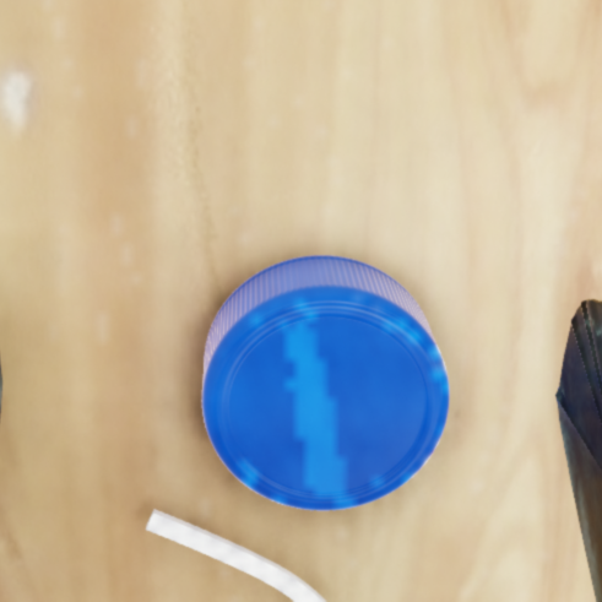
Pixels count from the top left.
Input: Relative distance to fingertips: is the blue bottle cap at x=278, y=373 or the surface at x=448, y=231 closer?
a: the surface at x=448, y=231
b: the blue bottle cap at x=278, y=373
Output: b: the blue bottle cap at x=278, y=373
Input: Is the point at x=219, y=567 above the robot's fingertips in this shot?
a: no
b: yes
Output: a: no
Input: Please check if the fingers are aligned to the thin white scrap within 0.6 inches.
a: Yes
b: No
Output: b: No
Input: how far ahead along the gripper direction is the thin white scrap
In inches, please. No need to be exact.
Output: 1 inch
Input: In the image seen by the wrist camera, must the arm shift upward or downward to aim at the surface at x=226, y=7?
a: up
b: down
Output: a: up
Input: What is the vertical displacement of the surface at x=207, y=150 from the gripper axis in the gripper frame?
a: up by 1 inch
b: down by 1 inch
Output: a: up by 1 inch
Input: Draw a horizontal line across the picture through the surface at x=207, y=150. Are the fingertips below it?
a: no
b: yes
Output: b: yes
